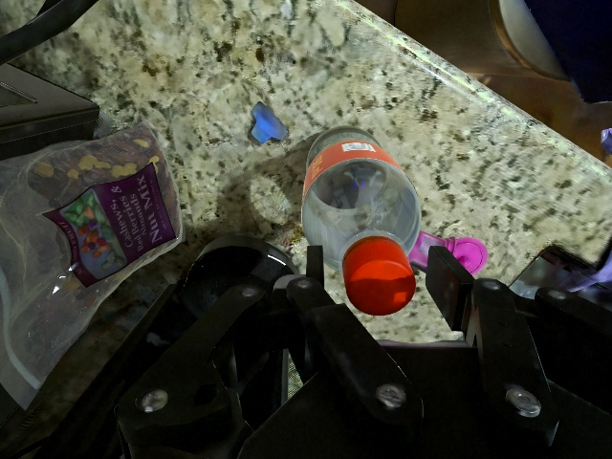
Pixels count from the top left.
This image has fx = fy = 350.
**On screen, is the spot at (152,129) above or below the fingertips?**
Above.

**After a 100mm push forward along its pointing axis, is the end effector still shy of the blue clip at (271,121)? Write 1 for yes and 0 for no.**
1

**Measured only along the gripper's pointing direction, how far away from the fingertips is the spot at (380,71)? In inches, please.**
7.3in.

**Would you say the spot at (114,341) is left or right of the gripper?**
Left.

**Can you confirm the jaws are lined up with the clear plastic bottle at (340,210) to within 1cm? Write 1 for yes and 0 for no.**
0

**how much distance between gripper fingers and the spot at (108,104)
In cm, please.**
29.8cm.

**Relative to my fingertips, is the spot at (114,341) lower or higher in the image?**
Lower.

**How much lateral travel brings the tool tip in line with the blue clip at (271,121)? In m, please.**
Left: 0.068m.

